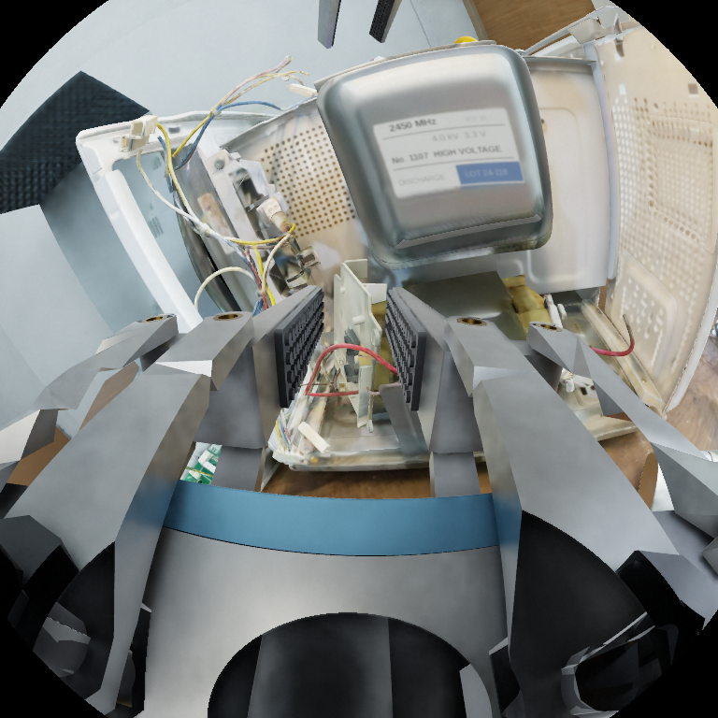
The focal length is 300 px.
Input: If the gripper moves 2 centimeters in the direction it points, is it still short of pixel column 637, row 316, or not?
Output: yes
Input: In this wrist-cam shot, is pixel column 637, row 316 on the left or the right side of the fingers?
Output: right
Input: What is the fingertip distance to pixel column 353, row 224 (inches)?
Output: roughly 5.1 inches
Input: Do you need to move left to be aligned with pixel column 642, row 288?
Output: no
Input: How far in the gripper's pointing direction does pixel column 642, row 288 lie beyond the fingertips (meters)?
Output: roughly 0.031 meters
